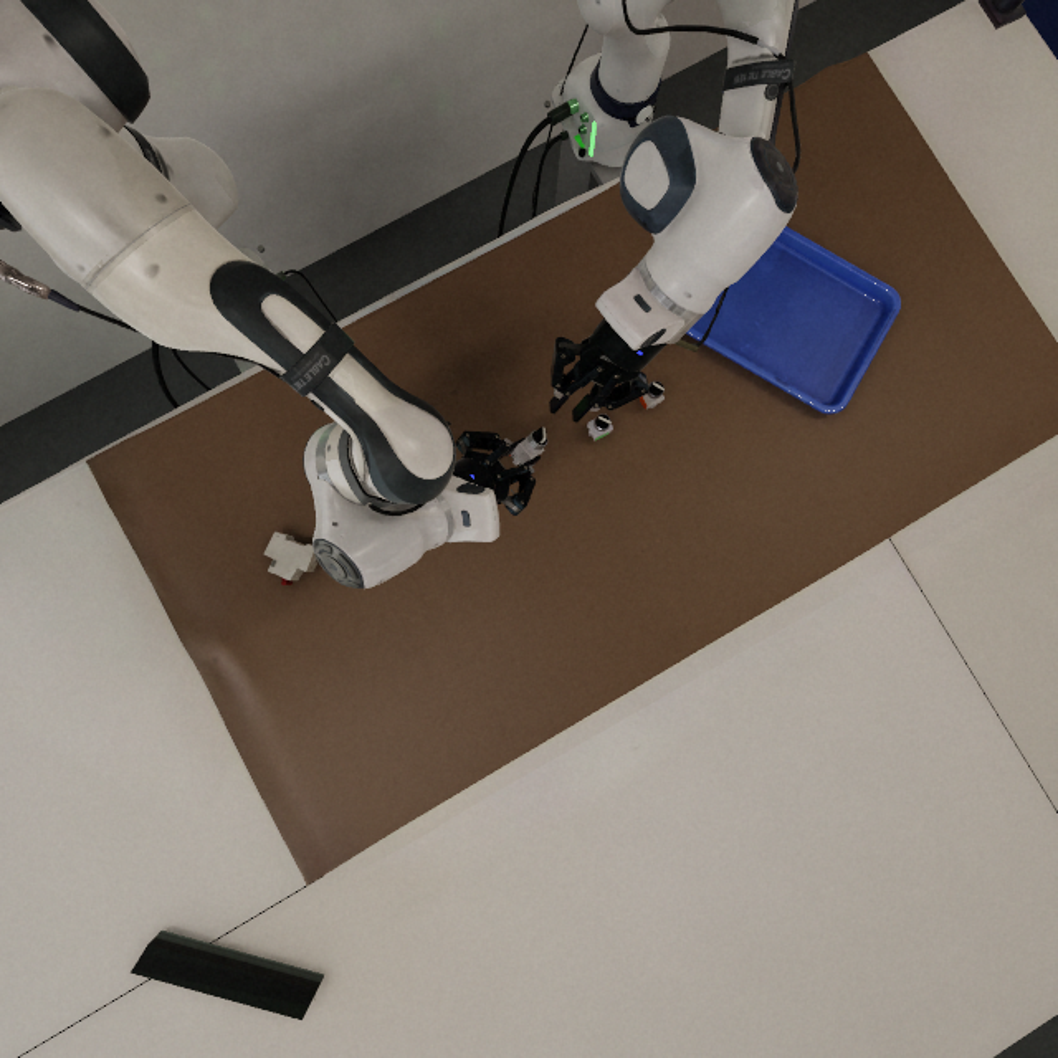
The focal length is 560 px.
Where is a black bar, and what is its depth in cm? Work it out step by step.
Position in the image: (288, 992)
Opposite edges: (143, 950), (314, 997)
Span in pixels = √((314 − 143)² + (997 − 950)²) = 177 px
Actual span ≈ 27.4 cm
Depth = focal length × actual span ÷ span in pixels = 560 × 27.4 ÷ 177 = 86.7 cm
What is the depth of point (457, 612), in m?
0.961
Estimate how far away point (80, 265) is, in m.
0.426
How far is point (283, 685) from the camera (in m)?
0.940
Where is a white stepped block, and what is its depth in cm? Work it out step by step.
Position in the image: (285, 561)
Opposite edges: (266, 549), (310, 571)
Span in pixels = √((310 − 266)² + (571 − 549)²) = 49 px
Actual span ≈ 7.9 cm
Depth = focal length × actual span ÷ span in pixels = 560 × 7.9 ÷ 49 = 90.3 cm
